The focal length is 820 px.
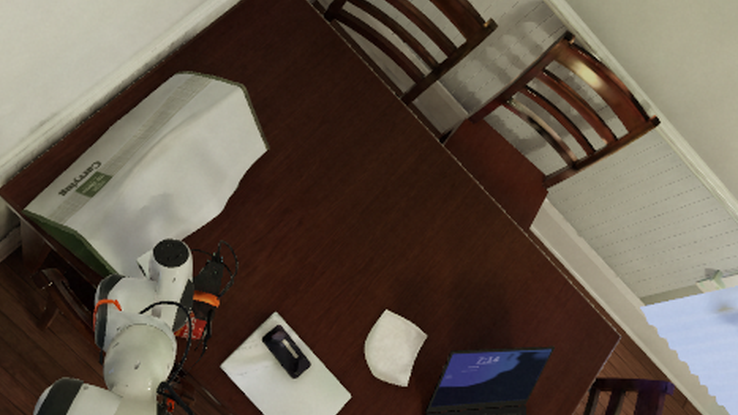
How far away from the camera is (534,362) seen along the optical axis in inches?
86.52

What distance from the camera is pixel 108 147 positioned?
1976mm

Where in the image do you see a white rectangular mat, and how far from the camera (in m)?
[301, 411], 2.041 m

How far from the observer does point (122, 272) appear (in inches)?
73.57

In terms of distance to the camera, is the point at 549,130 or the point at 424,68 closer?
the point at 549,130

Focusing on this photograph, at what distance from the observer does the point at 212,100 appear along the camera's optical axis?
6.470 ft

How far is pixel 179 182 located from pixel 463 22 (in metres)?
0.99

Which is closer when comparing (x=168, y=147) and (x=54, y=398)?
(x=54, y=398)

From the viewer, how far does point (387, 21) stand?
254.2 cm

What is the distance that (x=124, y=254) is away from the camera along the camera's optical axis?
6.138 feet

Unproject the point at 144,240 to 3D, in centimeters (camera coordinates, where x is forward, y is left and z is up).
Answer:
(192.3, 52.3, -7.8)

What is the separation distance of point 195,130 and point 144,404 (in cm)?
82.7

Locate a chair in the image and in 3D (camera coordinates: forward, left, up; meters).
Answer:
(512,183), at (2.898, -0.511, 0.084)

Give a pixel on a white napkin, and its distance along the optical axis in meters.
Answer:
(394, 336), 2.204 meters

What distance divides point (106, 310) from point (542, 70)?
1.64 meters

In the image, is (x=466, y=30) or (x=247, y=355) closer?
(x=247, y=355)

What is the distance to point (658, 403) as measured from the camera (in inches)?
90.19

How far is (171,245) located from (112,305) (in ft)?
0.59

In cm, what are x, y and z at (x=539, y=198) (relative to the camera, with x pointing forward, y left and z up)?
(293.1, -61.4, 3.4)

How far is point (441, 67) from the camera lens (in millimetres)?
2548
